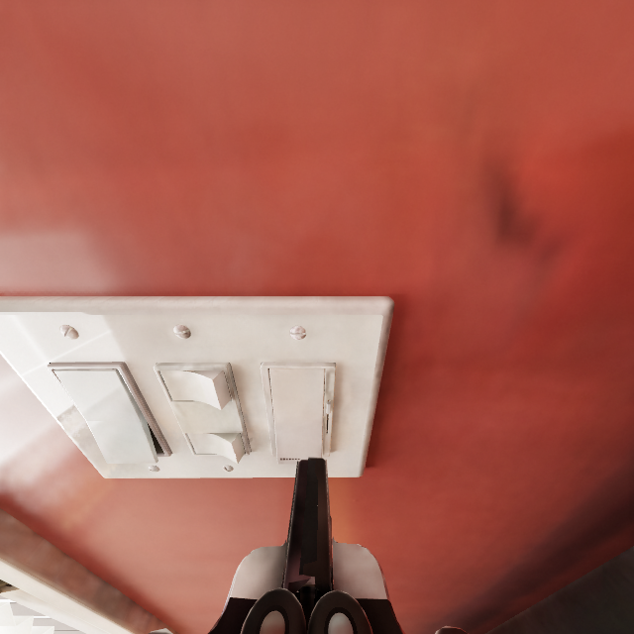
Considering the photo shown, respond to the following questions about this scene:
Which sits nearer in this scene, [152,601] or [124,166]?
[124,166]

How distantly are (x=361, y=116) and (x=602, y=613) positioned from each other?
0.268m

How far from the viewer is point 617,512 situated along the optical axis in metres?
0.157

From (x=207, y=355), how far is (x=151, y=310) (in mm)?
27

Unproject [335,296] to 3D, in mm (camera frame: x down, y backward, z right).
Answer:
(-8, -78, 7)

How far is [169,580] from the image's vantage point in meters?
0.228

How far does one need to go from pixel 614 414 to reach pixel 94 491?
0.344 metres

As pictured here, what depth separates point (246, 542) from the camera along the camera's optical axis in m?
0.182

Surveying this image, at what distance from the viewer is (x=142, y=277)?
76 millimetres

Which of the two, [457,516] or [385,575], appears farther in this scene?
[385,575]

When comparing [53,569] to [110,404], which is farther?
[53,569]

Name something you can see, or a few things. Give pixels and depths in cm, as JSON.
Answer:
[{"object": "switch plate", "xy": [149, 349], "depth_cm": 8.2}, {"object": "rocker switch", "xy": [125, 416], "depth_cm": 9.4}]

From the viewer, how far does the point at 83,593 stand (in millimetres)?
209

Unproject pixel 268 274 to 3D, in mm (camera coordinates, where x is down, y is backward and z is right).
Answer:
(-16, -75, -19)

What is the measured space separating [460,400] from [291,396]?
91 millimetres

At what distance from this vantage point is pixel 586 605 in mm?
112

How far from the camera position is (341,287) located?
0.254 feet

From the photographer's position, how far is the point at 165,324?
0.251 feet
